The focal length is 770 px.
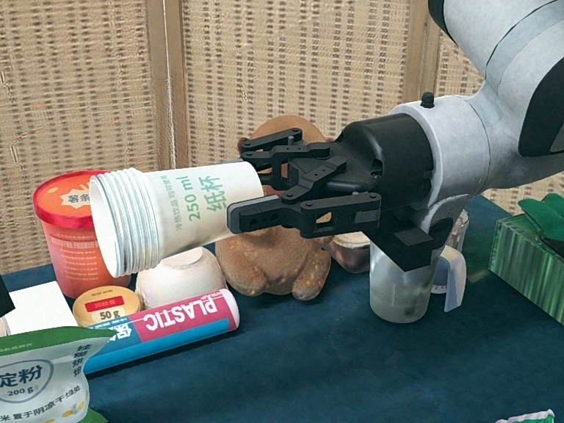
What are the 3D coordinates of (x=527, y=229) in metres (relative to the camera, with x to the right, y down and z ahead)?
(0.293, 0.021, 0.921)

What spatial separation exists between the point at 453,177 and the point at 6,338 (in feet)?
1.160

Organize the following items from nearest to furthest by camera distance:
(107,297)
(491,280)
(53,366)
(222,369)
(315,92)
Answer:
1. (53,366)
2. (222,369)
3. (107,297)
4. (491,280)
5. (315,92)

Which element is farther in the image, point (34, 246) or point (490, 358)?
point (34, 246)

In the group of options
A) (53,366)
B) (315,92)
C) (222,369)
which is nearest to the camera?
(53,366)

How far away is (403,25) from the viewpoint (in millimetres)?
1344

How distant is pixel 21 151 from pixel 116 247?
41.94 inches

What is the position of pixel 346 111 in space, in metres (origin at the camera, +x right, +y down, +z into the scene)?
(0.122, -0.187, 1.442)

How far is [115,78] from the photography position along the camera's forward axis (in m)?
1.479

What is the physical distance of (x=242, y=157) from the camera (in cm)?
60.1

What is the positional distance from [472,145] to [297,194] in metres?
0.152

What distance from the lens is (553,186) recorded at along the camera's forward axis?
1.240 meters

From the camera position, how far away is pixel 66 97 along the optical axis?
4.811 feet

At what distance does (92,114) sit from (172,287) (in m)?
0.743

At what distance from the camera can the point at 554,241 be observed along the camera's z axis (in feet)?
2.858

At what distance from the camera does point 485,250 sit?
1.014 metres

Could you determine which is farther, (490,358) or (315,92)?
(315,92)

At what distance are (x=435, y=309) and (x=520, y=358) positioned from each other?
113 millimetres

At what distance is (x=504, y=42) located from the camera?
575mm

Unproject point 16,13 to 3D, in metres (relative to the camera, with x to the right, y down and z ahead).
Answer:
(-0.475, -0.354, 1.375)

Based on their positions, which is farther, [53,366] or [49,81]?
[49,81]

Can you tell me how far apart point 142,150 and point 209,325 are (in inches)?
31.99

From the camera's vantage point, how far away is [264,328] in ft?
2.811
